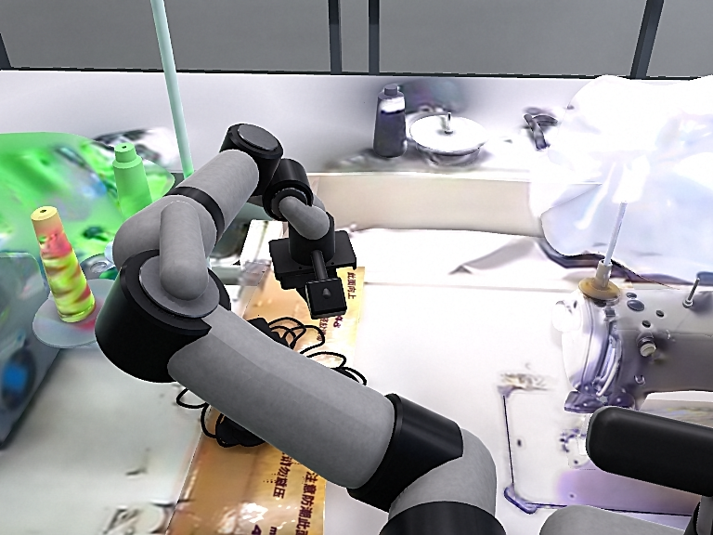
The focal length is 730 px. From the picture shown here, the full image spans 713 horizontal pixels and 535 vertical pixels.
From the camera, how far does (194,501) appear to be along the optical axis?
2.927ft

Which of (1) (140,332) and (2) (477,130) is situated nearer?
(1) (140,332)

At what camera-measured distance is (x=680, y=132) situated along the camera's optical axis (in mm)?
1541

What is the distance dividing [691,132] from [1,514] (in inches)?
56.60

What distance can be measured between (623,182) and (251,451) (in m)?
0.93

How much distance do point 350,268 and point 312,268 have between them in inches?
14.81

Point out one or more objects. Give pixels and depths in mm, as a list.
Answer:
- tan flanged disc [613,293]: 811 mm
- green thread cone [131,176]: 913 mm
- dark spool [384,137]: 1551 mm
- white round disc stand [438,133]: 1572 mm
- beige open box [344,195]: 1539 mm

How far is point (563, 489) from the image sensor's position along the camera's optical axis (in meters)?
0.90

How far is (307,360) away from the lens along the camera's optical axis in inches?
22.04

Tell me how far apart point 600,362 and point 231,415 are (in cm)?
44.6

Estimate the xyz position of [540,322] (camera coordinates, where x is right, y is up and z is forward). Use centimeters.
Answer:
(29.1, -8.7, 115.0)

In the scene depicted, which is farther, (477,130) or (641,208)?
(477,130)

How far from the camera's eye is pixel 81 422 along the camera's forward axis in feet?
3.31

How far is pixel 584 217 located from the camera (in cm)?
147.7

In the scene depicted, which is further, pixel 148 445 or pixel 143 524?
pixel 148 445

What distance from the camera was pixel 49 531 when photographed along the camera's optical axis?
0.87m

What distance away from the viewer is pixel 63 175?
1.46 m

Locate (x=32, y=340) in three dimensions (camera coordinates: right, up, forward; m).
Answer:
(-0.450, -0.101, 1.012)
